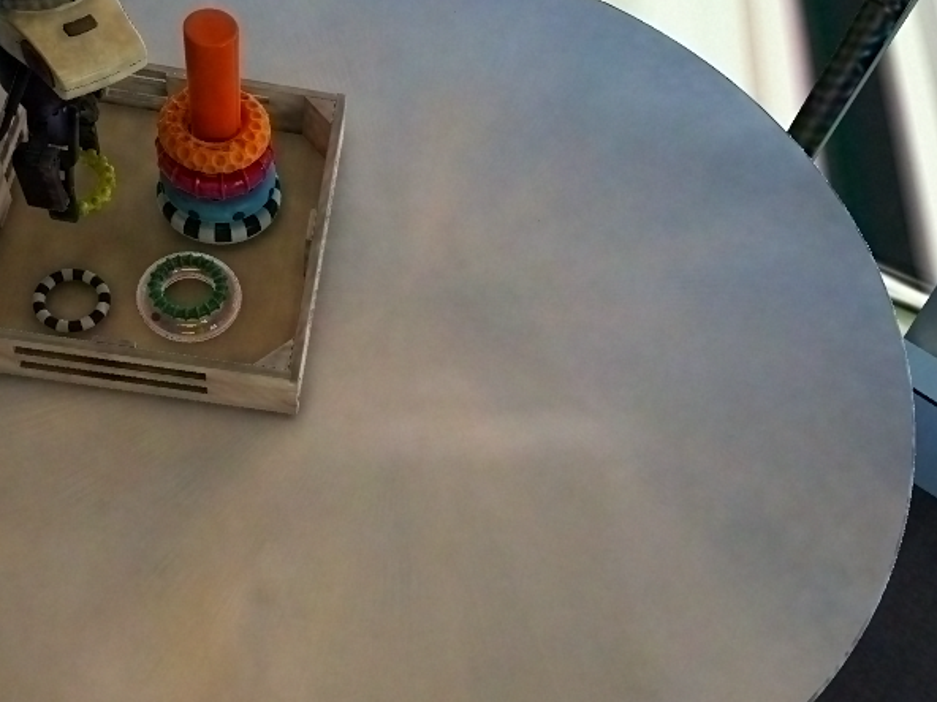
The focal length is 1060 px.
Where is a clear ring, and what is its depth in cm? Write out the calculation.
Position in the image: (203, 328)
Opposite edges: (136, 296), (241, 296)
Size in pixels = 241 - 136 = 105 px
Physical size ≈ 8.3 cm
Depth = focal length * physical size / size in pixels = 1060 * 8.3 / 105 = 83.8 cm
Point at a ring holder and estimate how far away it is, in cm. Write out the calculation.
Position in the image: (200, 41)
Opposite edges: (187, 76), (240, 74)
Size in pixels = sqrt((240 - 187)^2 + (76 - 74)^2) = 53 px
Physical size ≈ 3.9 cm
Depth = focal length * physical size / size in pixels = 1060 * 3.9 / 53 = 78.0 cm
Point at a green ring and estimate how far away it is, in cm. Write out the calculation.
Position in the image: (212, 301)
Opposite edges: (150, 291), (226, 282)
Size in pixels = sqrt((226 - 150)^2 + (291 - 282)^2) = 77 px
Physical size ≈ 6.0 cm
Depth = focal length * physical size / size in pixels = 1060 * 6.0 / 77 = 82.6 cm
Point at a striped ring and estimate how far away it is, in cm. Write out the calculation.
Position in the image: (56, 326)
Opposite edges: (32, 300), (110, 300)
Size in pixels = 110 - 32 = 78 px
Physical size ≈ 6.1 cm
Depth = focal length * physical size / size in pixels = 1060 * 6.1 / 78 = 82.9 cm
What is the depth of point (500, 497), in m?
0.83
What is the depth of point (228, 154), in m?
0.83
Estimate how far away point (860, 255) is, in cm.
100.7
